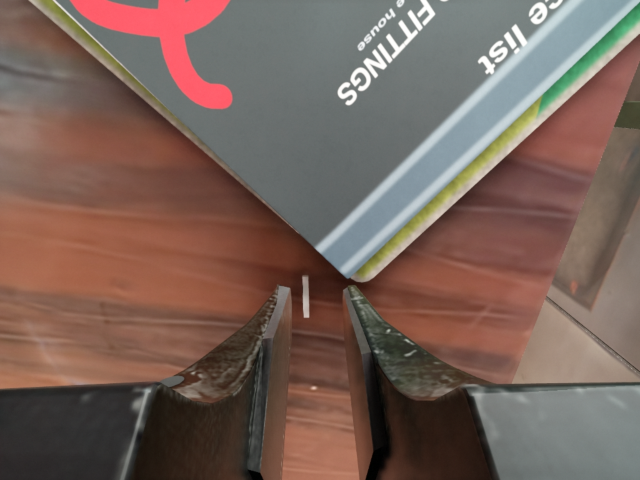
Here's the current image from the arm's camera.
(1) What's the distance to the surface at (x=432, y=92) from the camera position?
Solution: Approximately 122 millimeters
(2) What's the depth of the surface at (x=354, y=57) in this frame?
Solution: Approximately 118 millimeters
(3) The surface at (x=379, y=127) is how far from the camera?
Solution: Approximately 125 millimeters
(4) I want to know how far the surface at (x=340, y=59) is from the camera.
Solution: Approximately 118 millimeters
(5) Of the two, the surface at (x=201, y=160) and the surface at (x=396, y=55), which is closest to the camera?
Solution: The surface at (x=396, y=55)
